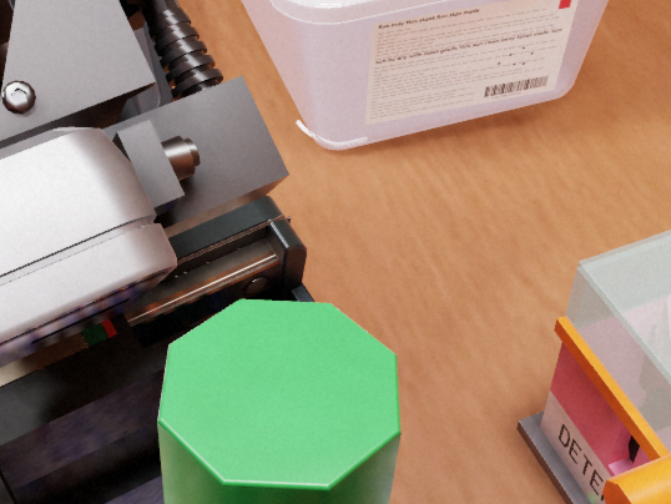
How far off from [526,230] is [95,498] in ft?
1.056

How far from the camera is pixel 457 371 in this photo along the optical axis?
1.478 ft

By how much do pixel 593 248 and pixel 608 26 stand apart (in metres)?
0.173

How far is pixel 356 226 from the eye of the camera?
0.507m

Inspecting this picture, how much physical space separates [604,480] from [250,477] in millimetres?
349

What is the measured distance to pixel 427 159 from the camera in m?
0.538

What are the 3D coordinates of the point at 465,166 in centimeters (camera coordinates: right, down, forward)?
(6.4, -4.2, 53.5)

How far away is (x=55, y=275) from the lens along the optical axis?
0.419ft

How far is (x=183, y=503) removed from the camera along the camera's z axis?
0.065 metres

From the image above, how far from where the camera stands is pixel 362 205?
0.516m

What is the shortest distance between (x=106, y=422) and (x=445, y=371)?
27.5 cm

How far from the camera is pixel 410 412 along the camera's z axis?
0.437 m

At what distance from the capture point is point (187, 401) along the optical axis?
6.3cm

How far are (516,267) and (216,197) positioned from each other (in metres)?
0.352

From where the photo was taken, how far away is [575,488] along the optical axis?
407 millimetres

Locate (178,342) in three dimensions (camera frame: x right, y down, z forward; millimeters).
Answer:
(-10, 6, 66)

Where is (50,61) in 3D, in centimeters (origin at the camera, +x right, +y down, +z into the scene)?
(-3.8, -2.5, 14.4)
